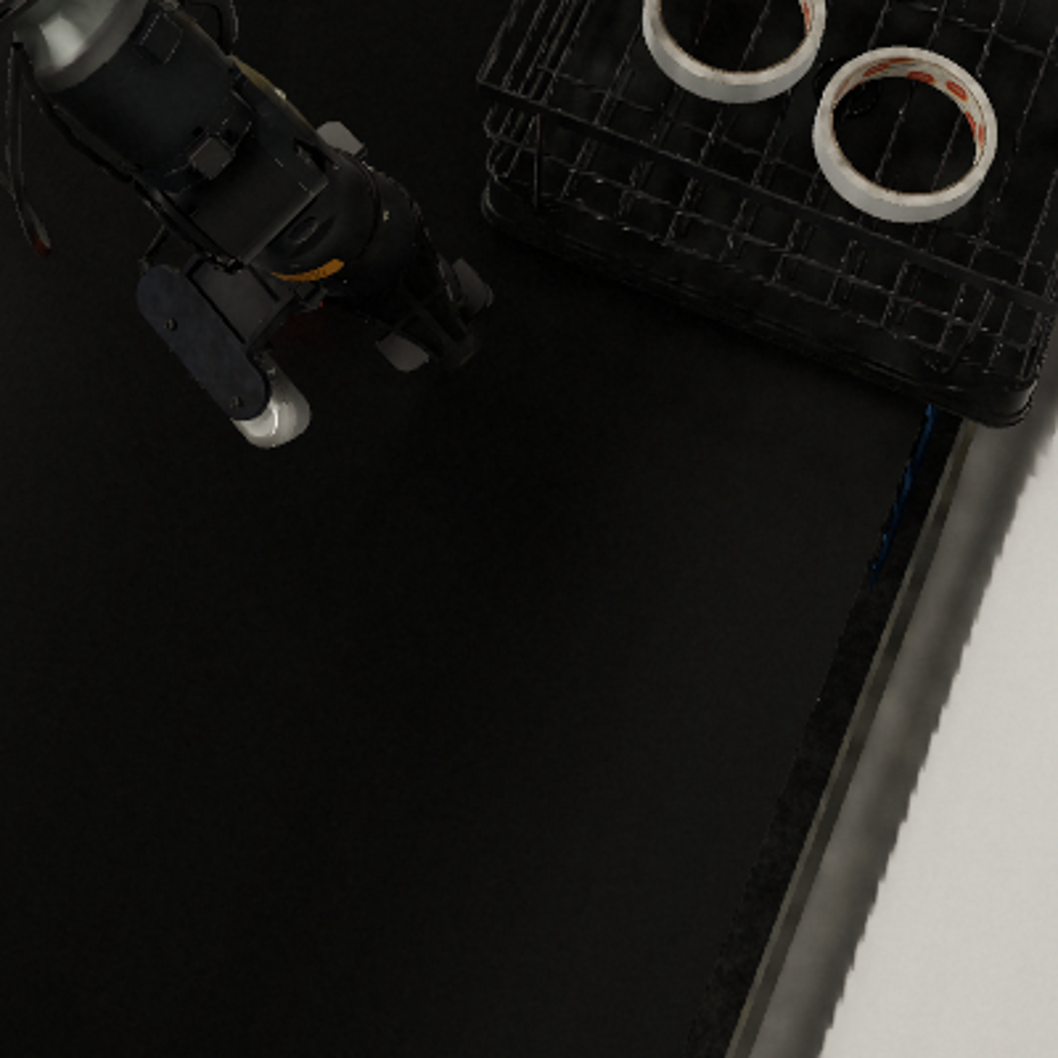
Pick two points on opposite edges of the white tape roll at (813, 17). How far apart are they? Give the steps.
Real size ≈ 9.2 cm
Edges: (643, 15), (824, 15)
Size in pixels = 824 - 643 = 181 px
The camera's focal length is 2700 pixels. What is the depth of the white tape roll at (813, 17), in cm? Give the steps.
Distance = focal length × real size / size in pixels = 2700 × 9.2 / 181 = 137.2 cm
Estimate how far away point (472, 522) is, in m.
1.29
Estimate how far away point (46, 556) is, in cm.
125.7
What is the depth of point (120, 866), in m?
1.20
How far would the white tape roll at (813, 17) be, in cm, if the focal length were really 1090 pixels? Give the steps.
Distance = focal length × real size / size in pixels = 1090 × 9.2 / 181 = 55.4 cm
